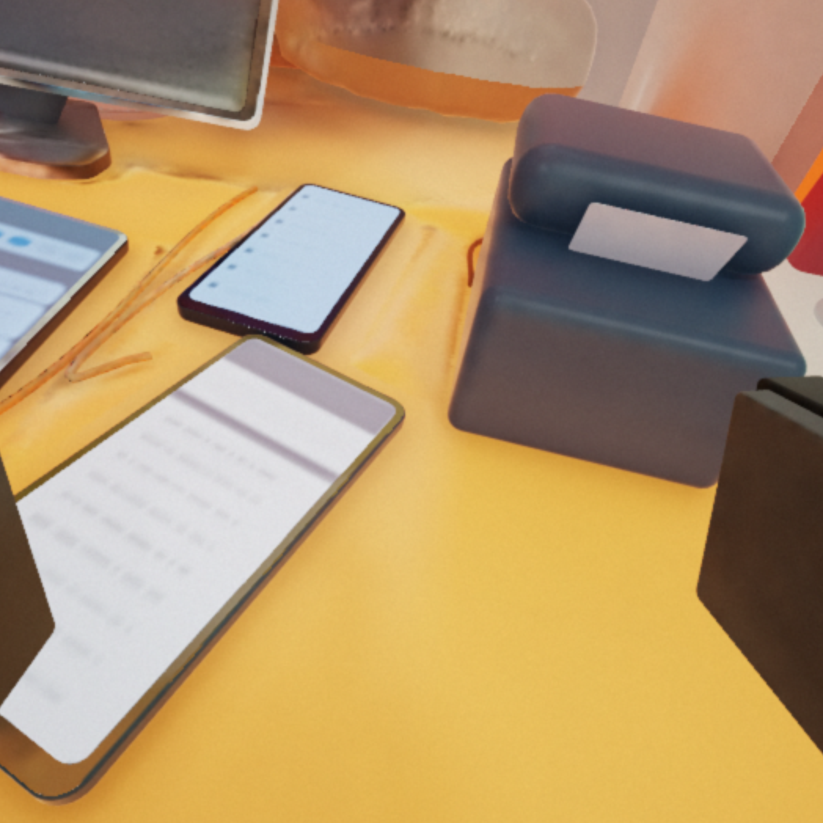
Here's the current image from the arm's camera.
* **the black box seen at <585, 233> offset left or right of the jaws:** 83 mm to the right
* **jaws-to-spot at pixel <558, 123> translation:** 79 mm to the right; 59 mm up; 216 mm forward
* **the spot at pixel <765, 374> horizontal side vs hand:** right
* **the spot at pixel <110, 41> lateral offset from the gripper axis:** 148 mm to the left
* **measured depth of the black box seen at <585, 233>:** 229 mm
